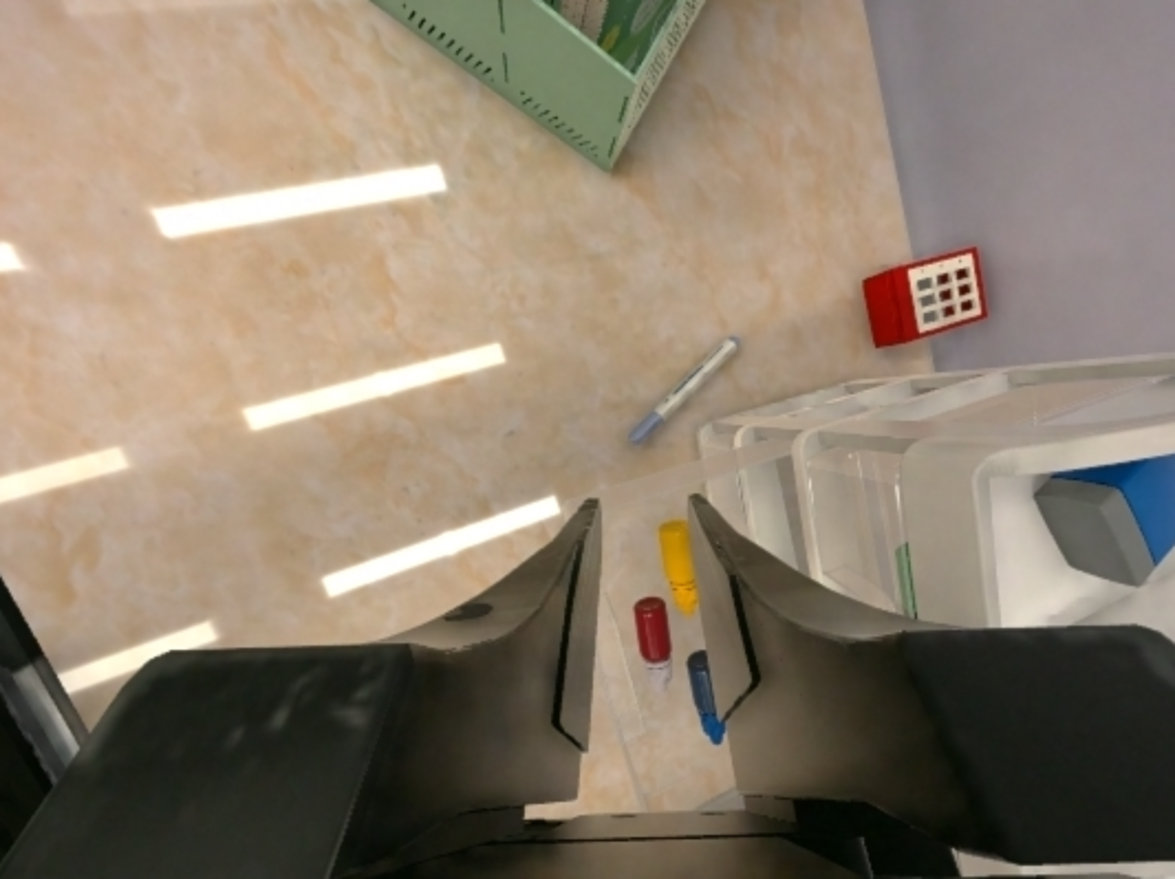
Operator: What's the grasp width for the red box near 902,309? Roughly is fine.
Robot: about 6 cm
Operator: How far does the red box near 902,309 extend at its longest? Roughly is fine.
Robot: about 11 cm
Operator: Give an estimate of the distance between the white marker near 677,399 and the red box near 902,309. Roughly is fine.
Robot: about 21 cm
